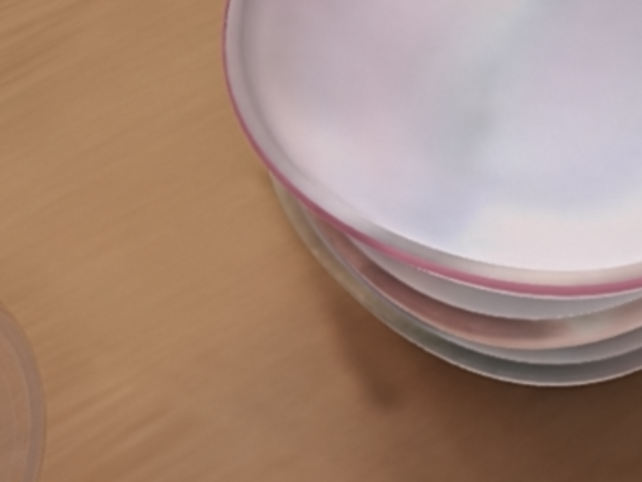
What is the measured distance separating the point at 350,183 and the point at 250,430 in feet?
0.245

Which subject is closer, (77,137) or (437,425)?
(437,425)

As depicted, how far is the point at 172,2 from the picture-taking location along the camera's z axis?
0.264m

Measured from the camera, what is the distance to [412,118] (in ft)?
0.562

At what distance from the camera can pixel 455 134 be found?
16.9cm

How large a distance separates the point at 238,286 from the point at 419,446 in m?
0.060

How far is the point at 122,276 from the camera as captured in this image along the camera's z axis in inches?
8.86

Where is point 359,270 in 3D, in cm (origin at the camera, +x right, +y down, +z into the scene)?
(0.7, 0.5, 14.2)

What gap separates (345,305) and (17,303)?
0.278ft

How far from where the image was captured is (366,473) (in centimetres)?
19.0

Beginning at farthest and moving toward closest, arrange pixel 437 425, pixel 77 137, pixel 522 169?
pixel 77 137 > pixel 437 425 > pixel 522 169

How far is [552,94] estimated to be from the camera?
16.7 cm

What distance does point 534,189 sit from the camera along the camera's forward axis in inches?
6.27

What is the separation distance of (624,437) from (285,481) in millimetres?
74

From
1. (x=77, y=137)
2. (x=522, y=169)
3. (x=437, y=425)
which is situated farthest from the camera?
(x=77, y=137)

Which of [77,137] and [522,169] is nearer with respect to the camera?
[522,169]

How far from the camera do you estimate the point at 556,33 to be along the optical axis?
172 millimetres

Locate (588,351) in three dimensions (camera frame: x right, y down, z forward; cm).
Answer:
(5.2, 2.2, 16.4)

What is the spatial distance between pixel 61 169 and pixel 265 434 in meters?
0.098

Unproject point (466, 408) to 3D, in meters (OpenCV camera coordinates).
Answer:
(0.033, 0.037, 0.191)

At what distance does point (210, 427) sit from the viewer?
203 millimetres

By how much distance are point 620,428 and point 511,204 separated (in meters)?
0.060
